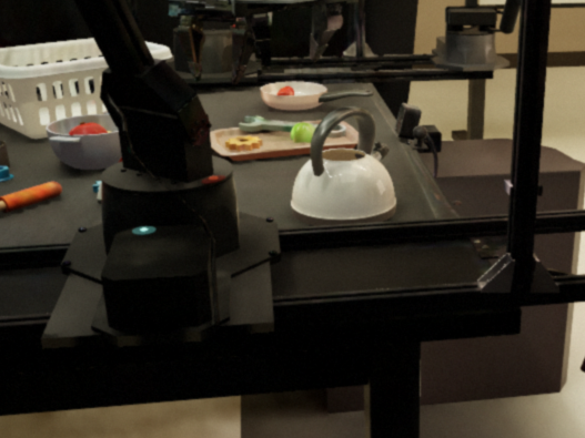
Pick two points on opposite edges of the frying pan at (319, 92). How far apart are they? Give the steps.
Physical size ~ 19.2 cm
Opposite edges: (260, 95), (371, 95)
Size in pixels = 371 - 260 = 111 px
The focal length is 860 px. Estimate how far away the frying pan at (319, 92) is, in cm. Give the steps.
Depth = focal length * physical size / size in pixels = 860 * 19.2 / 111 = 148.8 cm
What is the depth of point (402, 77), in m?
1.717
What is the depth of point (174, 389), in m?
0.811
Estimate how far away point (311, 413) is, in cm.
201.0
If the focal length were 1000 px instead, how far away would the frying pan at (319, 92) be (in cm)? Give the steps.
Depth = focal length * physical size / size in pixels = 1000 * 19.2 / 111 = 173.0 cm
